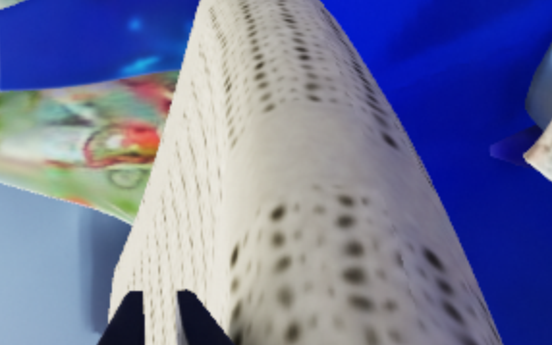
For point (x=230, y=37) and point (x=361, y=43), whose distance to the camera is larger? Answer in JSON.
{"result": "point (x=361, y=43)"}
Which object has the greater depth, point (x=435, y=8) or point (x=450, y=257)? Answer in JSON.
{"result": "point (x=435, y=8)"}
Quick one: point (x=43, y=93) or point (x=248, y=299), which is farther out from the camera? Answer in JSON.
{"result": "point (x=43, y=93)"}
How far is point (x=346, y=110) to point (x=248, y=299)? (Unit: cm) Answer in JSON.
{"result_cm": 6.3}
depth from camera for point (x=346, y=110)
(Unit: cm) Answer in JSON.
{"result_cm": 15.8}
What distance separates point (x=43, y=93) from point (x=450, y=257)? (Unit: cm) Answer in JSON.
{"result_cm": 57.8}
